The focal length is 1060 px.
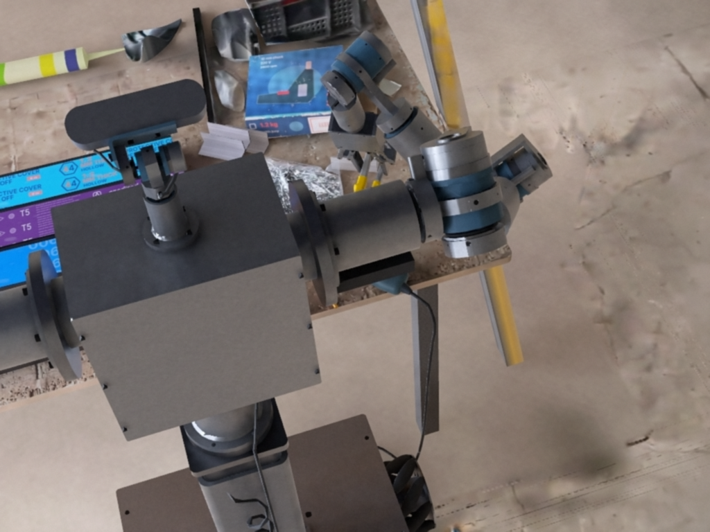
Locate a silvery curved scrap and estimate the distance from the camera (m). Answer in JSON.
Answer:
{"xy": [229, 91], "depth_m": 2.266}

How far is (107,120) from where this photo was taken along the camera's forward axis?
3.787 feet

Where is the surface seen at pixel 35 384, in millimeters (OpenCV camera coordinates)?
(-557, 206, 1851)

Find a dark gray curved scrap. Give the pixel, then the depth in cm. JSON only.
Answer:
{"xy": [231, 25], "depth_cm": 237.1}

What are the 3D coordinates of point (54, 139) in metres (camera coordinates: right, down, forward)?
(-0.630, -0.265, 2.231)

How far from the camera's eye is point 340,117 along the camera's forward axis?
167.5 cm

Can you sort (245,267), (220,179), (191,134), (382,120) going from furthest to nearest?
(191,134) → (382,120) → (220,179) → (245,267)

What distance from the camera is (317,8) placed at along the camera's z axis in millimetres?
2324

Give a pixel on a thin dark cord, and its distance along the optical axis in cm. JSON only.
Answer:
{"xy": [427, 382], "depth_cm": 208.5}

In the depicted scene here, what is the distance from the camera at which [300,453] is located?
225.8 cm

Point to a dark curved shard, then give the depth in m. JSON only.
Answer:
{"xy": [148, 46], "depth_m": 2.343}

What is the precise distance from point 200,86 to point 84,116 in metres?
0.129

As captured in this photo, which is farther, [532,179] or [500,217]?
[532,179]

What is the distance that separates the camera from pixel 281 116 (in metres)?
2.151

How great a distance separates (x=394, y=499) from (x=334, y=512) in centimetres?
12.6

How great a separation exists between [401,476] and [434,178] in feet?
3.758

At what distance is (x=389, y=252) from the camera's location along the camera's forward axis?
1.355 metres

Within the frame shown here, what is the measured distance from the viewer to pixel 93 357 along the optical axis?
1.254 meters

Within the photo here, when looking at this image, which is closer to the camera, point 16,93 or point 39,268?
point 39,268

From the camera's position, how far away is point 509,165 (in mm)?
1680

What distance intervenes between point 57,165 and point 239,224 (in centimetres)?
98.1
